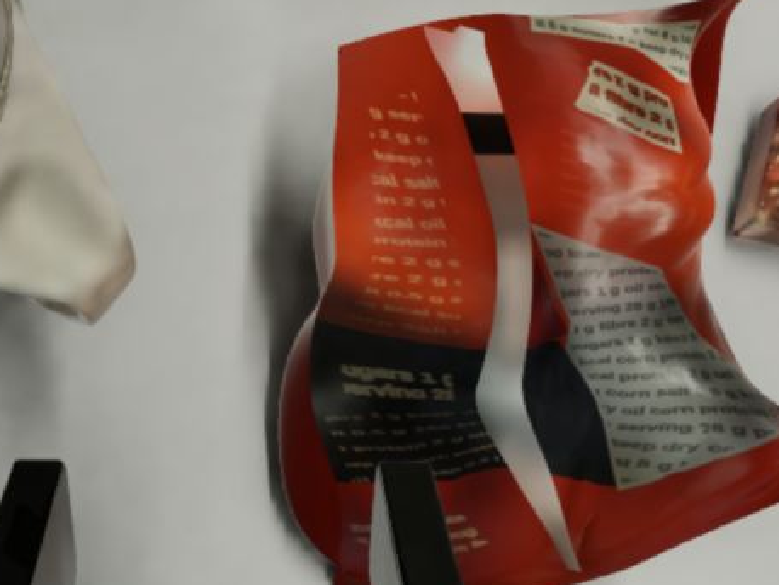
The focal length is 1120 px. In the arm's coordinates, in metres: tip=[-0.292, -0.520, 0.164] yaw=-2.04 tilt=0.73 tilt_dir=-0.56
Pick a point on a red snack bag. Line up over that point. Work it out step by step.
Red snack bag: at (480, 218)
Going straight down, the gripper lands at: (187, 534)
Gap right in the image ≈ 0.064 m
Gap up in the image ≈ 0.072 m
Image right, in the arm's axes = (cos(yaw), sin(yaw)) = (cos(-2.04), sin(-2.04)) = (-0.452, -0.892)
Image up, in the arm's axes = (-sin(yaw), cos(yaw)) = (0.892, -0.452)
Move = gap right × image right + gap up × image up = 0.064 × (-0.452, -0.892) + 0.072 × (0.892, -0.452) = (0.035, -0.090) m
Target = tip + move = (-0.292, -0.520) + (0.035, -0.090) = (-0.257, -0.610) m
Distance to move = √(0.035² + (-0.090)²) = 0.097 m
Lined up before moving (within 0.02 m)? 0.097 ≥ 0.02, so no
